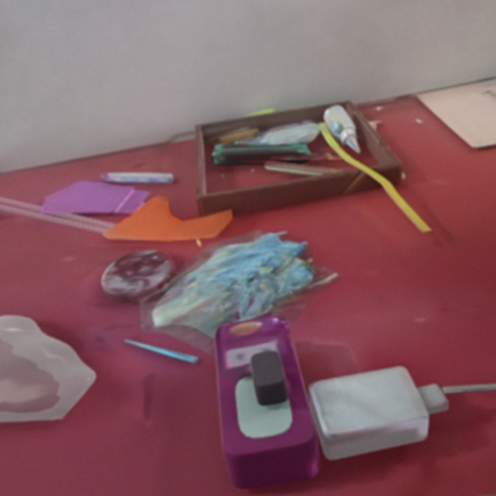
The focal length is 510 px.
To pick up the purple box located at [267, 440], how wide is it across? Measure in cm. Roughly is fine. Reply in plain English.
5 cm, roughly.
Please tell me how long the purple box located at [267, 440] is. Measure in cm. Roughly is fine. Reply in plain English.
It measures roughly 10 cm.
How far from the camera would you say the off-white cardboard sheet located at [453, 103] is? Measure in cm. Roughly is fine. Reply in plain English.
Approximately 69 cm.
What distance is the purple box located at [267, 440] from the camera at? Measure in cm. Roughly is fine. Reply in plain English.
Roughly 27 cm.
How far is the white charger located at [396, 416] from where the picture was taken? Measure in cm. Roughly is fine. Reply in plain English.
Its depth is about 28 cm.
